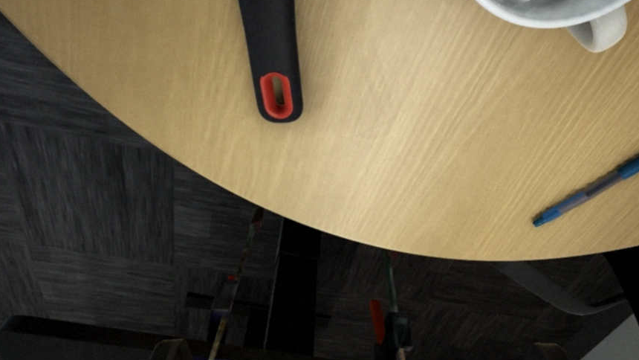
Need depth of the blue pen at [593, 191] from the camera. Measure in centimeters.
roughly 34.0 cm
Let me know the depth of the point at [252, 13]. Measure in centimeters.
roughly 24.3 cm
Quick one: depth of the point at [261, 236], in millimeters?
roughly 1362 mm
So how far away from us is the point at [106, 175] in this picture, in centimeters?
roughly 122.6 cm
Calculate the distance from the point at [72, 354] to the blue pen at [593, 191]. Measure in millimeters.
roughly 524 mm
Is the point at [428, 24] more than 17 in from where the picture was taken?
no
